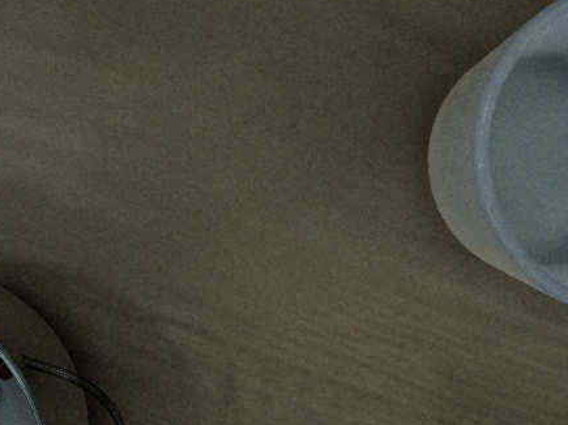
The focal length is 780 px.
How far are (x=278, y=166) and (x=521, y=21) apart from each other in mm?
96

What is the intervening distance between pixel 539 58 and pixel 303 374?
0.434 feet

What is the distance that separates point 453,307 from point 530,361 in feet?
0.106

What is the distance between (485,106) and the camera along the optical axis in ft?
0.577

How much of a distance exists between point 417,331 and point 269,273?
0.179ft

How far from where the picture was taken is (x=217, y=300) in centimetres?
27.0

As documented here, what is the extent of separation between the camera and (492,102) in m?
0.176

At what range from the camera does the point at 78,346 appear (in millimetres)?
273

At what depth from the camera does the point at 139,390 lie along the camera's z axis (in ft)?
0.894

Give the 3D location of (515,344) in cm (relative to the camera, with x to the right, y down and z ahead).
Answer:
(7.9, 4.5, 26.7)

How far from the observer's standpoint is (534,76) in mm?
258

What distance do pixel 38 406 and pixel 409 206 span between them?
0.438 ft

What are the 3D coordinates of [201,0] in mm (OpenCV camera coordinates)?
(-28, -72, 267)

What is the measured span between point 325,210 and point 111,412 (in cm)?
9.6

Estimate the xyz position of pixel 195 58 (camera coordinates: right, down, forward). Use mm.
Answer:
(-30, -53, 268)

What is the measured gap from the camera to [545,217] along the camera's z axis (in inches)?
10.22

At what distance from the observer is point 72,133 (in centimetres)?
27.0

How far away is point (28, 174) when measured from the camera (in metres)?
0.271
